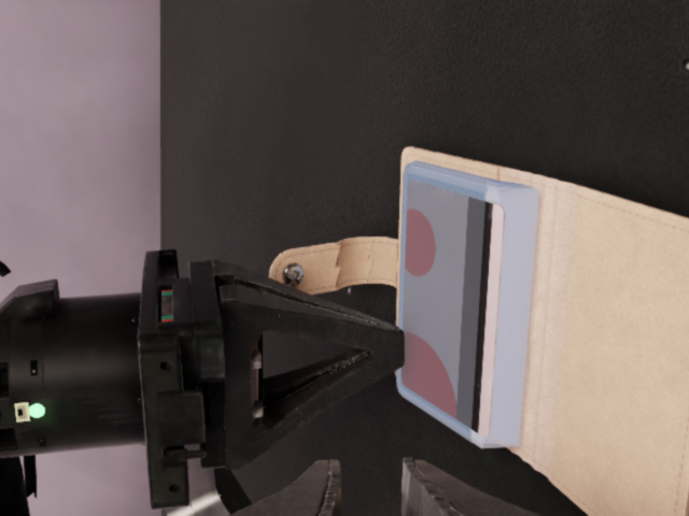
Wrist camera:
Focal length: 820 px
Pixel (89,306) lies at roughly 0.296 m from the camera.
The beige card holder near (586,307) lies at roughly 0.258 m from the camera.
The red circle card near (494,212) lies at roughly 0.275 m from the camera.
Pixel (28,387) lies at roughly 0.279 m from the camera.
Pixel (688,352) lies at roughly 0.219 m from the camera.
